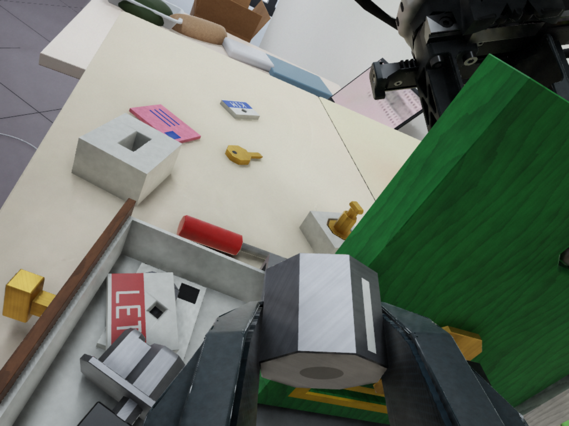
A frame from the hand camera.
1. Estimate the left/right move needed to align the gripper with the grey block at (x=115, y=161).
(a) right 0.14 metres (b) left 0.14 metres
b
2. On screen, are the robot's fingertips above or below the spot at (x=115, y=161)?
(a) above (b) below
b
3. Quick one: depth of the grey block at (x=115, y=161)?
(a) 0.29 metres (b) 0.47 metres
a
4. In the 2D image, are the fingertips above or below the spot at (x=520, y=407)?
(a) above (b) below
a
